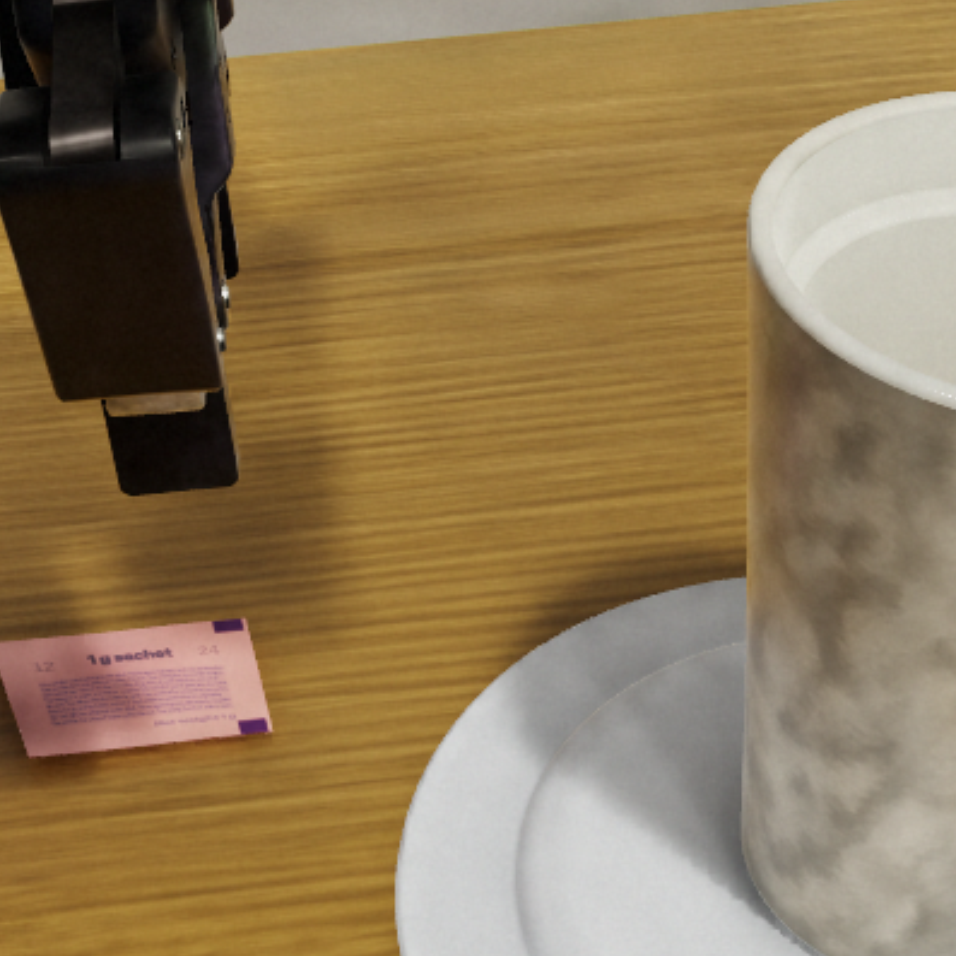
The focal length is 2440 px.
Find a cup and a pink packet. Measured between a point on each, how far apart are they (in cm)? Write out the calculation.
Cup: at (942, 757), depth ≈ 40.0 cm
Pink packet: at (208, 663), depth ≈ 53.0 cm
Difference in the image plane ≈ 11.8 cm
Depth difference = 53.0 - 40.0 = 13.0 cm
Total distance = √(difference in the image plane² + depth difference²) = √(11.8² + 13.0²) = 17.6 cm
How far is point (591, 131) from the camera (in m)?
0.692
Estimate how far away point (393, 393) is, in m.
0.604
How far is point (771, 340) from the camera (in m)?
0.378
